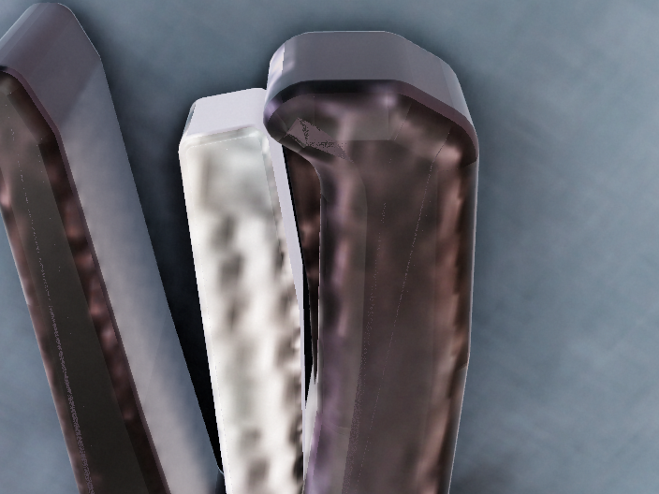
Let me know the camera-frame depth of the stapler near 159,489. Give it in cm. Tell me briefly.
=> I'd estimate 14.3 centimetres.
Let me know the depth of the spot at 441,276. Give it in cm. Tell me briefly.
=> I'd estimate 13.0 centimetres.
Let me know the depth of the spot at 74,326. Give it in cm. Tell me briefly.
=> I'd estimate 13.2 centimetres.
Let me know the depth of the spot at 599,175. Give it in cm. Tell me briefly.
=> I'd estimate 15.7 centimetres.
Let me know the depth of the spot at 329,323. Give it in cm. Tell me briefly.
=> I'd estimate 13.5 centimetres.
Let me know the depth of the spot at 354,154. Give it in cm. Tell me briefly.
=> I'd estimate 12.3 centimetres.
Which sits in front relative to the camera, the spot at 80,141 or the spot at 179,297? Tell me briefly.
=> The spot at 80,141, it seems.
